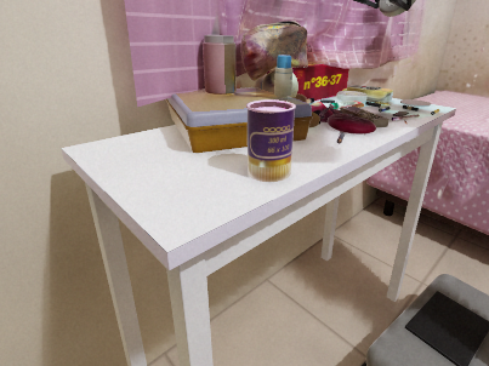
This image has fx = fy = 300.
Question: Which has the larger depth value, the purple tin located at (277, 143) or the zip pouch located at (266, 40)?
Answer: zip pouch

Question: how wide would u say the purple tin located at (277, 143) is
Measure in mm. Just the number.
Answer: 63

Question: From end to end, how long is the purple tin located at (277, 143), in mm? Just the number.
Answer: 99

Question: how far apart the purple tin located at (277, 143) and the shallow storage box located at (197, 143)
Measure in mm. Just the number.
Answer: 169

